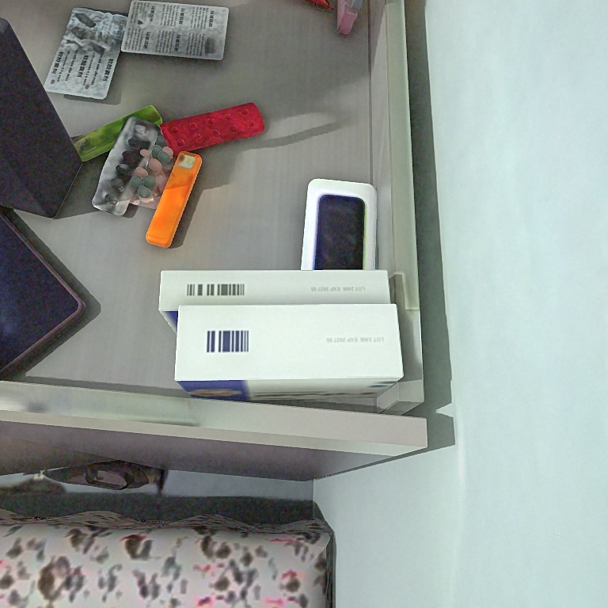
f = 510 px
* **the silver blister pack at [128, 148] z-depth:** 39.9 cm
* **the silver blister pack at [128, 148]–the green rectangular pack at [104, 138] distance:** 2.1 cm
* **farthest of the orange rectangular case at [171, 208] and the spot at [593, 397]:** the orange rectangular case at [171, 208]
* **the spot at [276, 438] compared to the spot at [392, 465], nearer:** the spot at [276, 438]
